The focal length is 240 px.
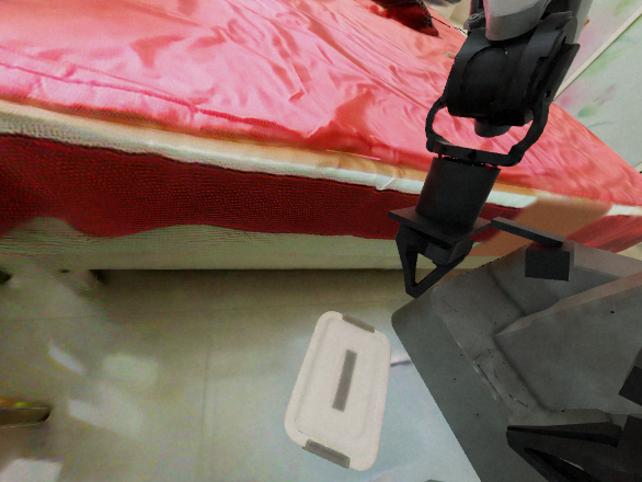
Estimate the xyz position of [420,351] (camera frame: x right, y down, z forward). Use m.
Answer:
(0.274, 0.308, 0.659)

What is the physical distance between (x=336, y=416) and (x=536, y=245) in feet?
1.55

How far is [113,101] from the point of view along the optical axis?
0.30 meters

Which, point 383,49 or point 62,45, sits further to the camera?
point 383,49

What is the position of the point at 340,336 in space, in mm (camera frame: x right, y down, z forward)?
(47, 235, 575)

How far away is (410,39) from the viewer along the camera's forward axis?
106.8 cm

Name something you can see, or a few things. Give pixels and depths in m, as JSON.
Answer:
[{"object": "small white lidded box", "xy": [316, 449], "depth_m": 0.430}]

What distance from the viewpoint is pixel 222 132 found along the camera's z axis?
0.34m

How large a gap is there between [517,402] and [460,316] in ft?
0.65

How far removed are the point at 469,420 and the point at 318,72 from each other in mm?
883

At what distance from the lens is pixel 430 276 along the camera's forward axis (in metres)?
0.26

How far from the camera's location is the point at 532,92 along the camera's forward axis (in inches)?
6.80

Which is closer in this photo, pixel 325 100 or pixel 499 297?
pixel 325 100

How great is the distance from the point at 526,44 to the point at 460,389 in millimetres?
664

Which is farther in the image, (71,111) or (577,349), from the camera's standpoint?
(577,349)

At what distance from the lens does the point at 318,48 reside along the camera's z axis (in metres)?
0.66

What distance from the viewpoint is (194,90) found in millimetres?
353

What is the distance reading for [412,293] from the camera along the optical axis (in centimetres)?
28.6
